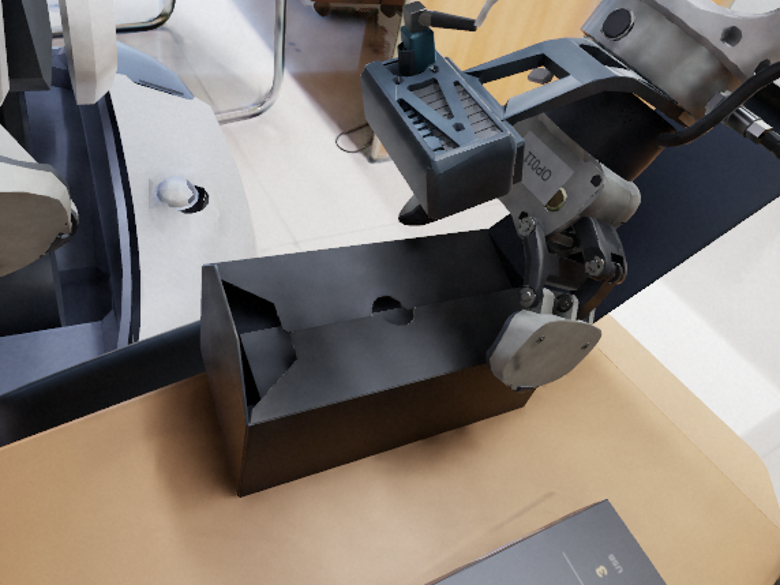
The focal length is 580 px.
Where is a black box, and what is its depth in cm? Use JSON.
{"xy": [417, 374], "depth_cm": 28.3}
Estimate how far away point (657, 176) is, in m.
0.35
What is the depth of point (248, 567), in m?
0.27
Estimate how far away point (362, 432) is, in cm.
29.4
